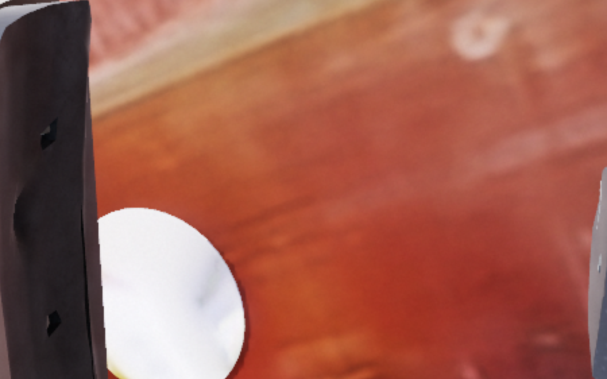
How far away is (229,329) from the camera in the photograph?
197 millimetres

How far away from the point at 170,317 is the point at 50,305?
0.425 feet

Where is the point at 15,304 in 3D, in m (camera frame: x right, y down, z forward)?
(-0.024, 0.010, 0.067)

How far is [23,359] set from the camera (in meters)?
0.070

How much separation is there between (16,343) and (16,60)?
2.4 centimetres

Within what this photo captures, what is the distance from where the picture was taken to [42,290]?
0.073 metres

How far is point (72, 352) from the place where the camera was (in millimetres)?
80

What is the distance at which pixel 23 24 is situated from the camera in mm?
62

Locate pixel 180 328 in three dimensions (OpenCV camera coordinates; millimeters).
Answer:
(-31, 35, 203)

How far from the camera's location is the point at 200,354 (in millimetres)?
202

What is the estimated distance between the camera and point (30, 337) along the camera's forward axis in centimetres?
7.2

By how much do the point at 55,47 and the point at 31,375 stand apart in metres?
0.029

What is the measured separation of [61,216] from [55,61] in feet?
0.049

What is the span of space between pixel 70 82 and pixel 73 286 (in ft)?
0.067

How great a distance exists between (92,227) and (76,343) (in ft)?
0.040

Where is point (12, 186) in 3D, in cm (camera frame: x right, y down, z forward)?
(-2.4, 0.0, 6.4)

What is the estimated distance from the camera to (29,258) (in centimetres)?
7.0

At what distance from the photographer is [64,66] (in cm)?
7.1
